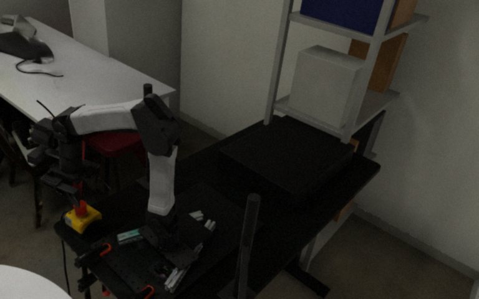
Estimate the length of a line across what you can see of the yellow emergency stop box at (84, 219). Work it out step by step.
True size ≈ 10.3 cm
Opposite edges: (69, 230), (98, 211)
Apparent size = √((98 − 69)² + (230 − 211)²) = 35 px
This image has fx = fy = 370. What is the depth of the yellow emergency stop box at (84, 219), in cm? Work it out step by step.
Distance = focal length × true size ÷ apparent size = 370 × 10.3 ÷ 35 = 108.9 cm
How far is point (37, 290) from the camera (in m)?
1.071
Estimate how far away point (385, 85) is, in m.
1.999
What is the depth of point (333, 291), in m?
2.016
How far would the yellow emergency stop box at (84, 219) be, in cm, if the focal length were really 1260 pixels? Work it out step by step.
Distance = focal length × true size ÷ apparent size = 1260 × 10.3 ÷ 35 = 370.8 cm
